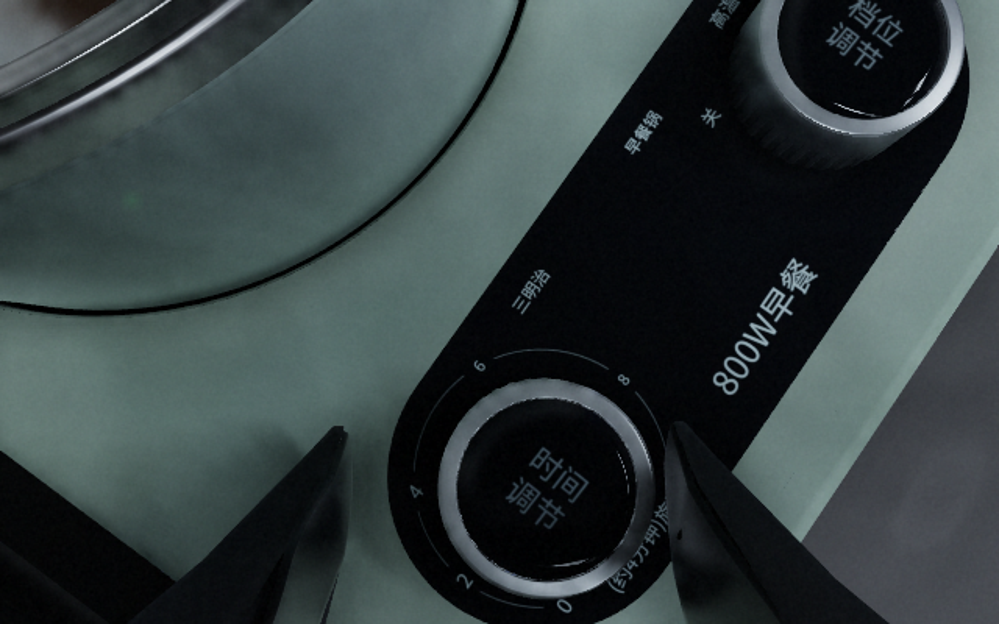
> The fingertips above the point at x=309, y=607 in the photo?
Yes
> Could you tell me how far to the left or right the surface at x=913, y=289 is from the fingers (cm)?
Right by 7.0 centimeters
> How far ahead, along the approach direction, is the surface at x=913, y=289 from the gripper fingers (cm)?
2.4 centimeters
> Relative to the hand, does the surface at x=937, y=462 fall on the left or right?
Right
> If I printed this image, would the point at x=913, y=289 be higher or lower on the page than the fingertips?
Higher
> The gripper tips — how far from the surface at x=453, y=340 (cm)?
2.3 centimeters
